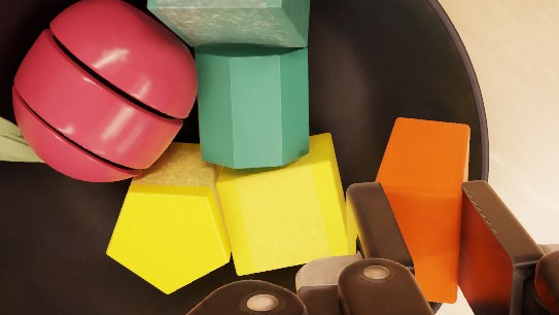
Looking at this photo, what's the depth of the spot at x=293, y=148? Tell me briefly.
About 25.9 cm.

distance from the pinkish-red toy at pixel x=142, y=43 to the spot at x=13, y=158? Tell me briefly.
Somewhere around 5.9 cm.

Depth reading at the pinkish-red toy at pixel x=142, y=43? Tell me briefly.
Approximately 23.3 cm.

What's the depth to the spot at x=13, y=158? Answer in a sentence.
The camera is 25.2 cm from the spot at x=13, y=158.

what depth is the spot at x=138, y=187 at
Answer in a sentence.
It's roughly 25.2 cm from the lens.

